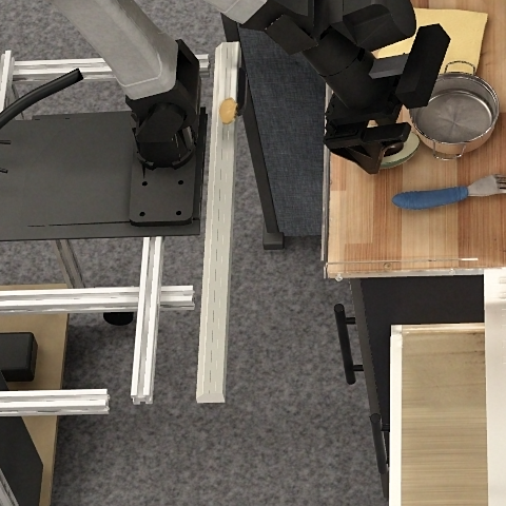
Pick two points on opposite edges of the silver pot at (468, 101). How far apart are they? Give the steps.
Physical size ≈ 9.9 cm
Edge pixels: (421, 140), (489, 84)
Apparent size = √((489 − 421)² + (140 − 84)²) = 88 px
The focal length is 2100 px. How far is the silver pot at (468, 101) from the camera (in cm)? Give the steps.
Depth = focal length × physical size / apparent size = 2100 × 9.9 / 88 = 236.2 cm
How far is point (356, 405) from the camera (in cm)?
283.3
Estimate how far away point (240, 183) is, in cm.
304.4
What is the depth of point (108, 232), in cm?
228.4
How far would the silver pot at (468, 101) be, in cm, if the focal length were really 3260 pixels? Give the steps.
Depth = focal length × physical size / apparent size = 3260 × 9.9 / 88 = 366.8 cm
